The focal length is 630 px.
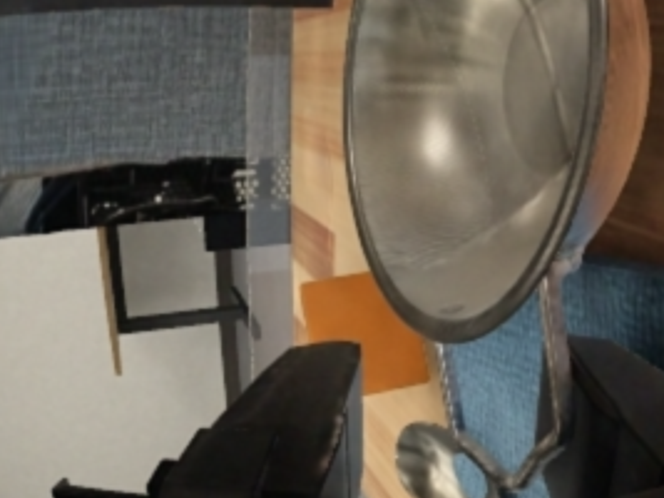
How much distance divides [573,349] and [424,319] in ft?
0.106

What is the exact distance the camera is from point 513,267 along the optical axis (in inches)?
4.63

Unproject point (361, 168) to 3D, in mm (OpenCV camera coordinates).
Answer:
(7, -19, 150)

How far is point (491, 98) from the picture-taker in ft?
0.454

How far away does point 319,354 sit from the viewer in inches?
3.75

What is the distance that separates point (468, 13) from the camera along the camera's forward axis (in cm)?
13.7

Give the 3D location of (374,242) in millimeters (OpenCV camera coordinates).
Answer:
(9, -1, 140)

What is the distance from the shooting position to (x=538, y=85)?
0.122m

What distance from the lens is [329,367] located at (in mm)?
90

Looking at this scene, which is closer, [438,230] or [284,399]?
[284,399]

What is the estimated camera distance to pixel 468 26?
0.455 ft

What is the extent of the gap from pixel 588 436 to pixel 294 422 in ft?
0.116

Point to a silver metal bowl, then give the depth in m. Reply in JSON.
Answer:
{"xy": [481, 183], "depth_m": 0.139}

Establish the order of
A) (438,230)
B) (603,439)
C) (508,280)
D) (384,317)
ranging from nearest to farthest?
(603,439)
(508,280)
(438,230)
(384,317)

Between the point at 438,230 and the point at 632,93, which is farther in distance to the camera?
the point at 438,230

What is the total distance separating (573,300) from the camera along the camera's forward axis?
112 mm

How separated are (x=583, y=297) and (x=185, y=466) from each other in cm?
8.0

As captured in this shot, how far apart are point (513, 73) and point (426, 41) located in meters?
0.026
